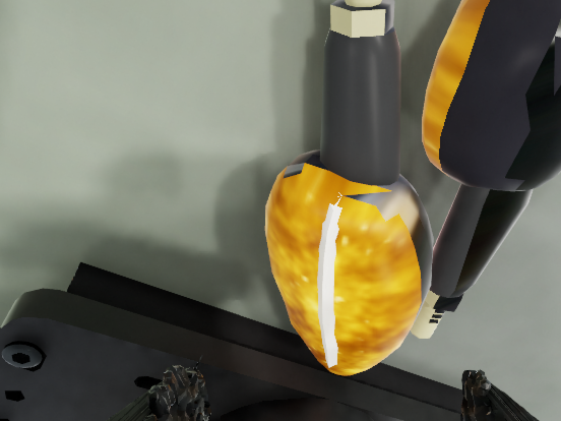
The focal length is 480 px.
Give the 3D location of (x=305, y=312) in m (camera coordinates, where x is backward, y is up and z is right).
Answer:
(-0.125, -0.027, 0.007)

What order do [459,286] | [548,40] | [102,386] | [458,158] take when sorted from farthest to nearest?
1. [102,386]
2. [459,286]
3. [458,158]
4. [548,40]

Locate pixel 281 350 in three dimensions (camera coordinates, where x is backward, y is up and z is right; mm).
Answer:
(-166, -48, 0)

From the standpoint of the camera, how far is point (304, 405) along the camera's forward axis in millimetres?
151

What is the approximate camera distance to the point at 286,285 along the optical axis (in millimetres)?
124

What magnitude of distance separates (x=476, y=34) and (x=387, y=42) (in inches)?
0.67

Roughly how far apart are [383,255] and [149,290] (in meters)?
0.08

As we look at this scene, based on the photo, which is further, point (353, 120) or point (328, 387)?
point (328, 387)

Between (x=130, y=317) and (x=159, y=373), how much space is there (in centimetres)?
1.8

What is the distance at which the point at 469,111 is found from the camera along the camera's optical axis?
0.09 m

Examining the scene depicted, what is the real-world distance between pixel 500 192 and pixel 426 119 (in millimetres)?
24

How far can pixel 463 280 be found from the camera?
12.2 cm

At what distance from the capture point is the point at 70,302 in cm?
13.4

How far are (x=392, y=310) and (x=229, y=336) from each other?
0.07 meters

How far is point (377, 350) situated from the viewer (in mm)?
127

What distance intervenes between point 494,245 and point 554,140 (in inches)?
1.26

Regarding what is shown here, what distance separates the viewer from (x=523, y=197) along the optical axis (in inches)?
4.25

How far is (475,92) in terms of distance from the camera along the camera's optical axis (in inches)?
3.52

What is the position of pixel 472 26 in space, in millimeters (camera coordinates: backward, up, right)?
(-86, 34, 36)

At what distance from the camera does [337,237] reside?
0.11 metres

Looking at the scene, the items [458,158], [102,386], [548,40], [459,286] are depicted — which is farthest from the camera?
[102,386]

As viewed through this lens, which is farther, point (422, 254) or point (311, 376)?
point (311, 376)

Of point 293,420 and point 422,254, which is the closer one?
point 422,254
